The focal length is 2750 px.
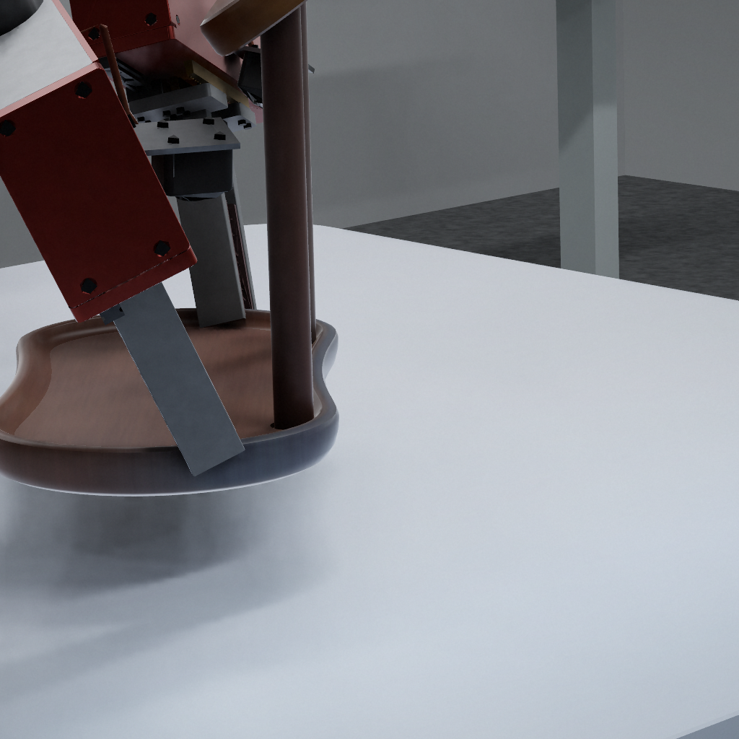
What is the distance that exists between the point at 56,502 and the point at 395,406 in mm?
199

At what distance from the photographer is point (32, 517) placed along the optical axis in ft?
3.636

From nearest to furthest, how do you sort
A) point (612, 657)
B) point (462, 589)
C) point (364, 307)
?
1. point (612, 657)
2. point (462, 589)
3. point (364, 307)

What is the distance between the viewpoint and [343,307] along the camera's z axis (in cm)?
147.8

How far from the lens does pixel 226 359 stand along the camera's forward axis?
1139mm

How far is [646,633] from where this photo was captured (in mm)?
944

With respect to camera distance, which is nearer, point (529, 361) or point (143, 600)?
point (143, 600)

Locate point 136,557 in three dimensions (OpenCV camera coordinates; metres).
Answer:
(-0.089, 0.072, 1.050)

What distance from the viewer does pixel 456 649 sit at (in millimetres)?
935

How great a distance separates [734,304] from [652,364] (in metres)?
0.143

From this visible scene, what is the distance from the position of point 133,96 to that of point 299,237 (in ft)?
0.700

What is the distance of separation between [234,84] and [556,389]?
0.685 ft

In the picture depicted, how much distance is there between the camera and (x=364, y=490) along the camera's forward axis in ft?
3.706

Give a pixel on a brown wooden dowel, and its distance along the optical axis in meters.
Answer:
(290,242), 1.008 meters

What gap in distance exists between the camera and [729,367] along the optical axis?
4.316 feet

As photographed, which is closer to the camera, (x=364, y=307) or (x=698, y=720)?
(x=698, y=720)

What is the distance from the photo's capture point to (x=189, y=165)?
3.046ft

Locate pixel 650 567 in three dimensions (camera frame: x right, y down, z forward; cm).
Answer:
(10.4, 7.3, 101.6)
